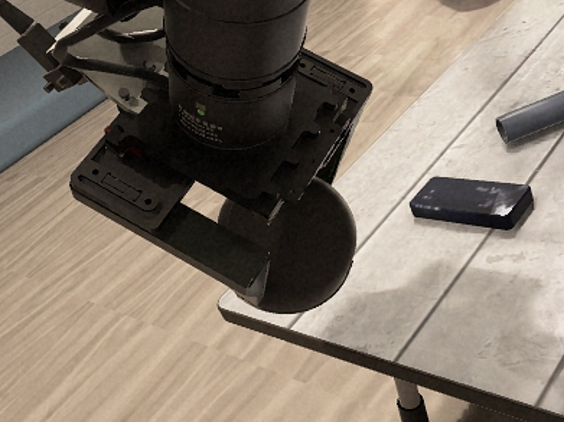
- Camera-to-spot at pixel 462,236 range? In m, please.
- Approx. 0.52 m.
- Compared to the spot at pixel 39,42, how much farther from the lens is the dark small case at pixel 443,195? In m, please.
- Approx. 0.20 m.
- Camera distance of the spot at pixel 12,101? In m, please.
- Approx. 2.21 m.
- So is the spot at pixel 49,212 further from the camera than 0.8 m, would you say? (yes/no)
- Yes.
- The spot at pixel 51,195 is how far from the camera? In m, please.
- Approx. 1.76 m.
